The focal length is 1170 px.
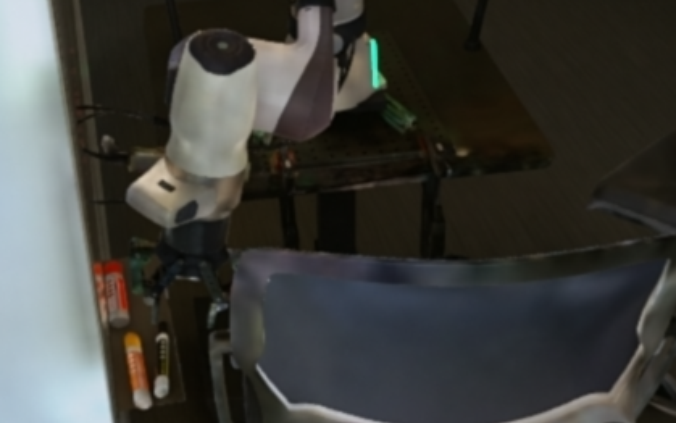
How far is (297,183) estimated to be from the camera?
1776mm

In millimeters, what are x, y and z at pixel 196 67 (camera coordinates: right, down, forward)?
(-142, -143, 1163)

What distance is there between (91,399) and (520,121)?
106.8 centimetres

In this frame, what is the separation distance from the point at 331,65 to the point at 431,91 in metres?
0.77

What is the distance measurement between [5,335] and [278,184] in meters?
0.82

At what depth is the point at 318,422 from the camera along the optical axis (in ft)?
4.21

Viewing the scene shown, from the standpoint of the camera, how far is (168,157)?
1.23 m

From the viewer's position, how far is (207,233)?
49.50 inches

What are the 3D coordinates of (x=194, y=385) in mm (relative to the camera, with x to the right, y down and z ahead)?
(-336, 405, 2690)

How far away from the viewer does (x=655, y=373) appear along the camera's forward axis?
1419 mm

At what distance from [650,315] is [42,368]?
2.151 feet

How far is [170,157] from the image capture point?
4.012 feet

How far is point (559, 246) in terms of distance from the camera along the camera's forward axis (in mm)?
3172

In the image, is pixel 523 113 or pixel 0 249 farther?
pixel 523 113

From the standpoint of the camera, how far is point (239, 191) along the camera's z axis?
4.112 feet
